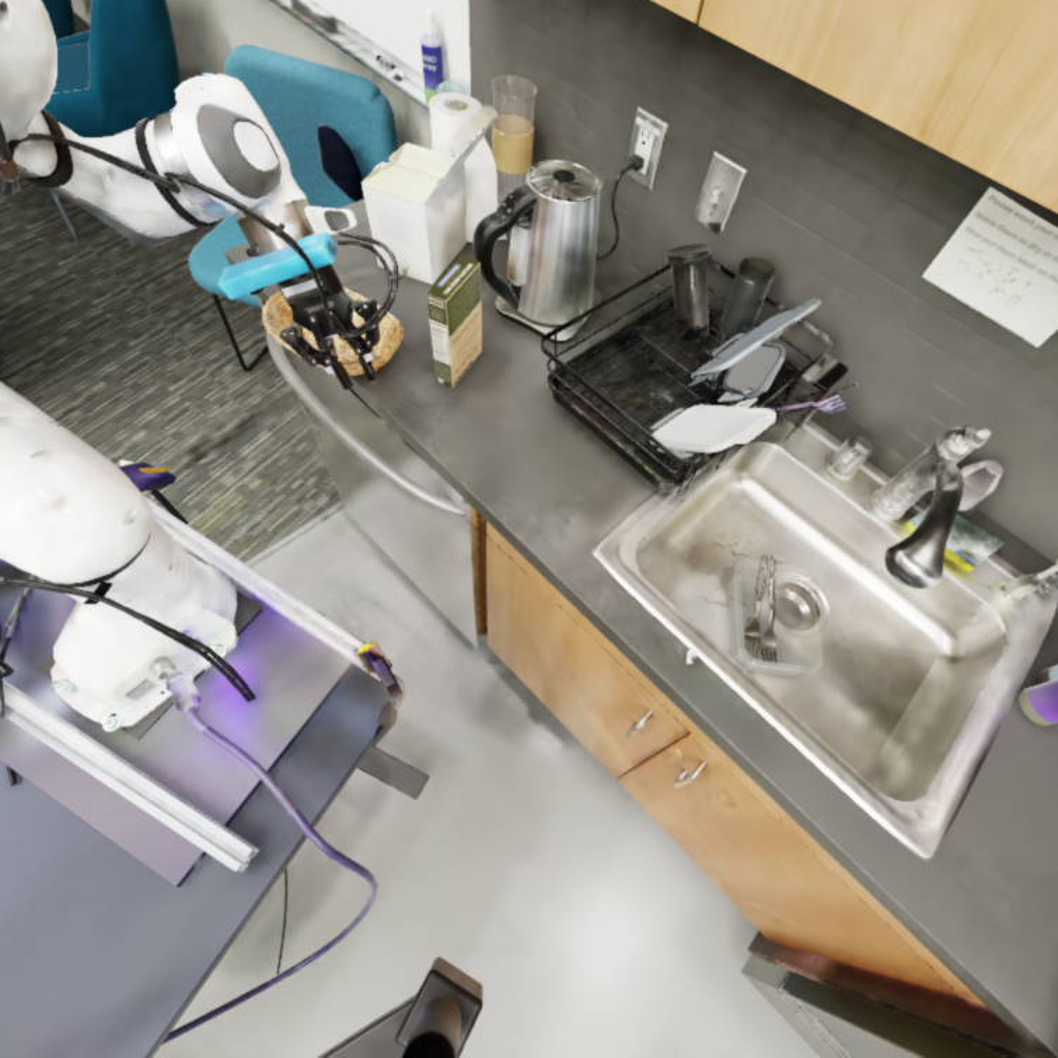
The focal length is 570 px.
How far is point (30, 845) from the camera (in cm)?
64.0
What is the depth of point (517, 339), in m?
1.023
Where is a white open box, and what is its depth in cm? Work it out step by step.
Position in the image: (404, 189)
Edge pixels: (371, 172), (466, 195)
Apparent span = √((466 - 371)² + (195 - 172)²) = 98 px
Real span ≈ 17.1 cm
Distance = focal length × real span / apparent span = 570 × 17.1 / 98 = 99.5 cm
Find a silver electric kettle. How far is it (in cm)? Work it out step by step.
Position in the image: (554, 272)
Edge pixels: (473, 233), (596, 248)
Apparent span = √((596 - 473)² + (248 - 233)²) = 124 px
Real span ≈ 20.2 cm
Distance = focal length × real span / apparent span = 570 × 20.2 / 124 = 92.9 cm
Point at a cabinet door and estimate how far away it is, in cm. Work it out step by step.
Position in the image: (601, 690)
Edge pixels: (486, 593), (652, 755)
Apparent span = √((652 - 486)² + (755 - 593)²) = 232 px
Real span ≈ 45.5 cm
Distance = focal length × real span / apparent span = 570 × 45.5 / 232 = 111.8 cm
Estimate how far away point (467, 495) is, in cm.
86.6
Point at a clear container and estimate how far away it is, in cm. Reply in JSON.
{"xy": [795, 627], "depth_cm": 92.9}
